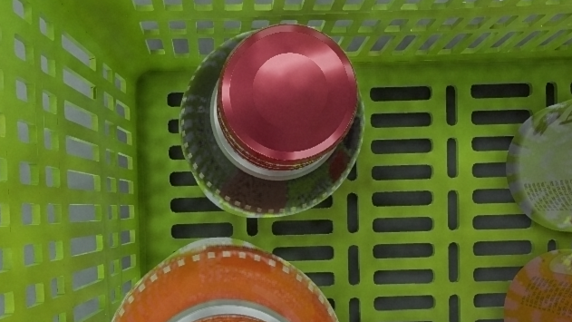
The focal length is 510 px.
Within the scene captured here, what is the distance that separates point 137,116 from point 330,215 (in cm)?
11.3

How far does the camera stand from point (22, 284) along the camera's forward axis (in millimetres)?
132

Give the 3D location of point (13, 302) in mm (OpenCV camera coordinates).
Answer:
(-74, 38, 127)

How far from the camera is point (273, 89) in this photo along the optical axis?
13.8 cm

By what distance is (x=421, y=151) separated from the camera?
0.29 metres

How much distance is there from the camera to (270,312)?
4.42 inches

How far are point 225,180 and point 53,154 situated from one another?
0.186 feet

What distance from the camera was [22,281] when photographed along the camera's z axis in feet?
0.43

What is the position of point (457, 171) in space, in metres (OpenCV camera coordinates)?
(0.089, 0.007, 0.285)

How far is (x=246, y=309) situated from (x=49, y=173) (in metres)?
0.19

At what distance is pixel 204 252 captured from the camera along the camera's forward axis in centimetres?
12.7

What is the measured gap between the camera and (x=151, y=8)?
0.21m

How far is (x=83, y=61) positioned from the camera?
0.876 feet

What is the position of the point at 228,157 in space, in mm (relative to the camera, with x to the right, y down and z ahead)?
(-19, -1, 161)

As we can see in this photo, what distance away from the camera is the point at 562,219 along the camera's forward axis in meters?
0.25
